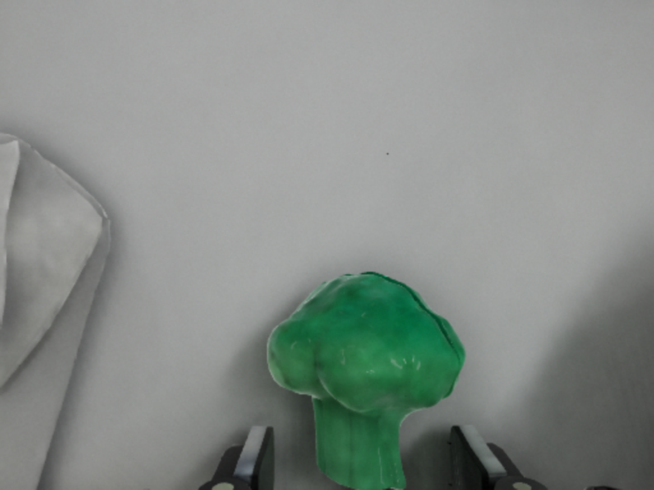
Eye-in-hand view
Need depth of the point at (305, 351) from the camera.
Maybe 14.8 centimetres.
the depth at the point at (562, 377)?
18.9 centimetres.
what depth is the point at (184, 334) at
19.1 centimetres or so.
the depth at the point at (608, 296)?
Somewhere near 19.4 centimetres.
